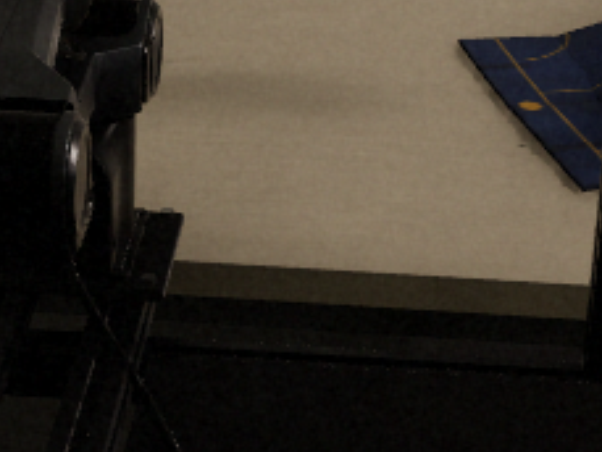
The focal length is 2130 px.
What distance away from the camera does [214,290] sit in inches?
53.00

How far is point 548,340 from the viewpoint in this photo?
1.390 meters

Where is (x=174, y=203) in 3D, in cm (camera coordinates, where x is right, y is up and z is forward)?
(-8.4, 1.5, 141.8)

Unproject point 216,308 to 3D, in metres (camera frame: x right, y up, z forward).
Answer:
(-0.055, -0.054, 1.397)

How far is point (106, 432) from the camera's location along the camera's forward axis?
1100mm

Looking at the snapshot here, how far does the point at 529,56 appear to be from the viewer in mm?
1680

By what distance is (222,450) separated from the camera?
1134mm

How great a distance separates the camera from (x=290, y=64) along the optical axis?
5.458ft

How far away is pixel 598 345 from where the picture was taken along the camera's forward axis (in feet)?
3.971

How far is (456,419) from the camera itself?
1.174m

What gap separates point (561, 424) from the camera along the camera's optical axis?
46.21 inches
